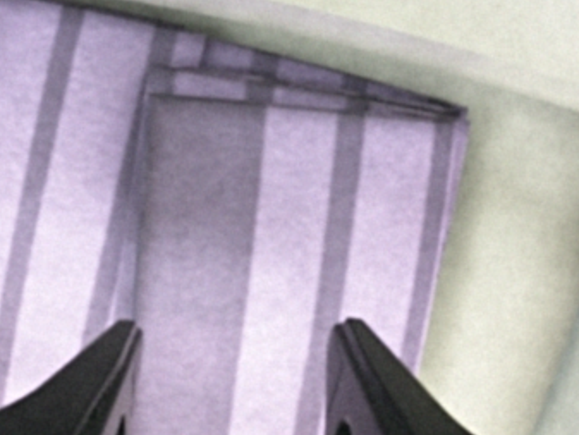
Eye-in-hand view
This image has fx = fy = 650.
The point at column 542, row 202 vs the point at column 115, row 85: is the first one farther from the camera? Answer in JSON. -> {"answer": true}
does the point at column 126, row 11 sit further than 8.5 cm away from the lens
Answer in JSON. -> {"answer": true}
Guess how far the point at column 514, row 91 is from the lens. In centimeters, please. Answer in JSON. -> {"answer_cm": 18.6}
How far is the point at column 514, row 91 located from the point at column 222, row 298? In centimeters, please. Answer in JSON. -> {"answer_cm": 10.6}
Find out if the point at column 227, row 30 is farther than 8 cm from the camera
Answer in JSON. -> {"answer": true}
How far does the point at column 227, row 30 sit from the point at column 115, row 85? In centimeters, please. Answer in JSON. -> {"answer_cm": 3.5}
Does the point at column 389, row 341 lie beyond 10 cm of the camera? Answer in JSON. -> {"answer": true}
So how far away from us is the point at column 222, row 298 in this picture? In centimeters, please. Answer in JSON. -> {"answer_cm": 17.0}
